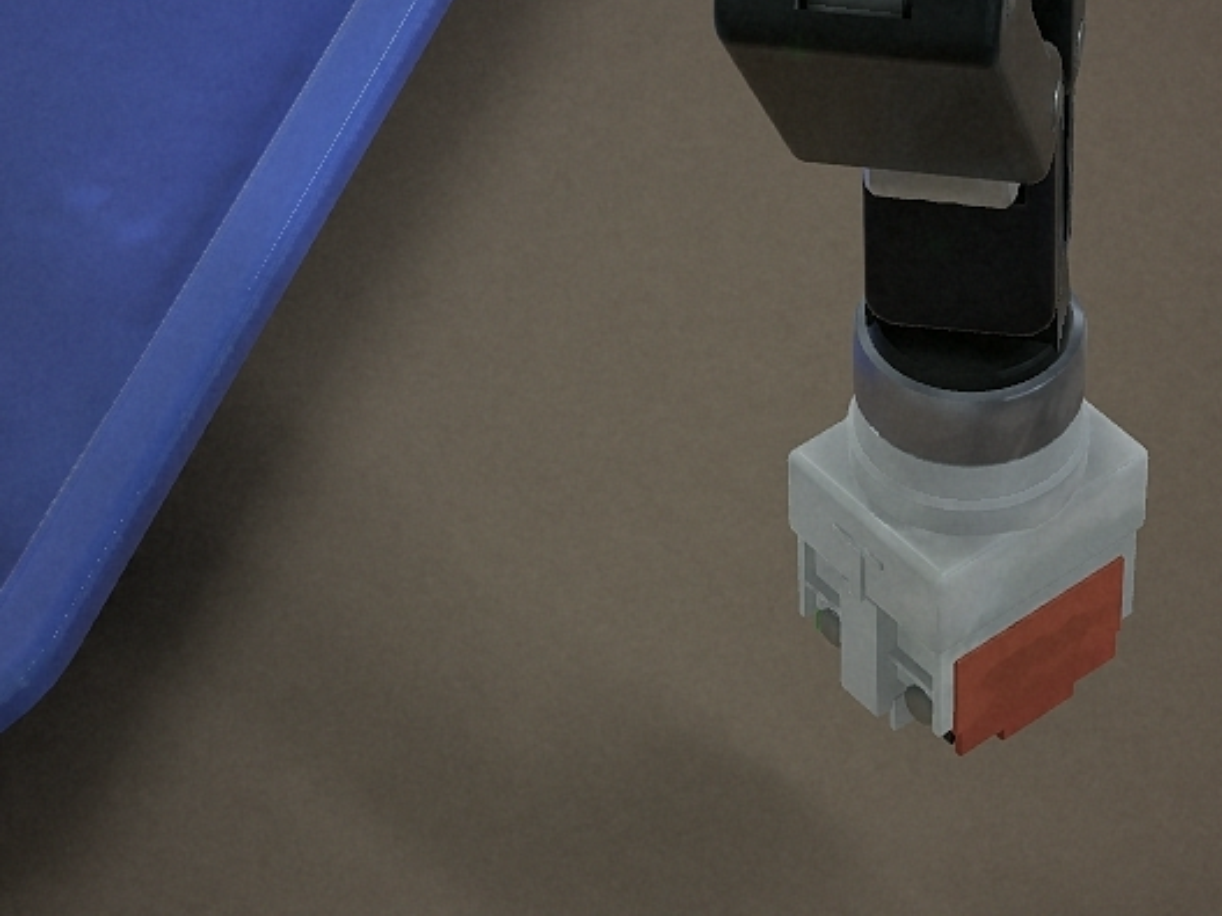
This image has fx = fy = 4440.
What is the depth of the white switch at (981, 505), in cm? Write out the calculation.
Physical size ~ 4.6 cm
Edges: (798, 557), (1147, 459)
Apparent size = sqrt((1147 - 798)**2 + (557 - 459)**2) = 362 px
Depth = focal length * physical size / apparent size = 4440 * 4.6 / 362 = 56.4 cm
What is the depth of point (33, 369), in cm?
67.7
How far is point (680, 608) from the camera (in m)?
0.641
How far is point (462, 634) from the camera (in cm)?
63.8
